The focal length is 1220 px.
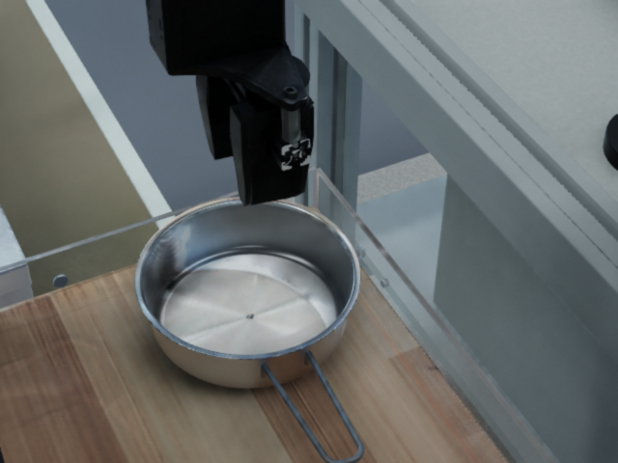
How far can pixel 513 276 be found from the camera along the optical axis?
0.853 m

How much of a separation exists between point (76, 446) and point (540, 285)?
1.364 ft

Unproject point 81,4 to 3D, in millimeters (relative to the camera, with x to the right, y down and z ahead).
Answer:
(-307, -307, 1648)

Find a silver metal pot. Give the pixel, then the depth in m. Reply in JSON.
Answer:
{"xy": [205, 315], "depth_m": 0.545}

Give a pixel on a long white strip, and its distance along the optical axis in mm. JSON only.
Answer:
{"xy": [116, 135], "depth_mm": 758}

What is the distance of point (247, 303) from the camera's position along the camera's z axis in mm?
551

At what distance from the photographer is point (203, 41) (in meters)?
0.440

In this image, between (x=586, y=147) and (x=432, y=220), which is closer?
(x=586, y=147)

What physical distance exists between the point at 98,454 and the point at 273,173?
134 millimetres

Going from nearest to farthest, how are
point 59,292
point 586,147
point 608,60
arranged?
point 59,292, point 586,147, point 608,60

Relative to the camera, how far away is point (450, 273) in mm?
943

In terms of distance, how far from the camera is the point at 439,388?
1.696 feet

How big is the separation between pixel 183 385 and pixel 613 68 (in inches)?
15.30

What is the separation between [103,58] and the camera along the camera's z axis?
1559 millimetres

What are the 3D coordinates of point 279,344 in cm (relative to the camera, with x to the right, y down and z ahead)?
(-1.3, 5.0, 53.3)

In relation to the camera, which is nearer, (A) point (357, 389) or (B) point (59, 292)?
(A) point (357, 389)

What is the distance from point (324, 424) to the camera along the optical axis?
0.503 metres

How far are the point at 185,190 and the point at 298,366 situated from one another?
34.84 inches

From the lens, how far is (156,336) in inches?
20.58
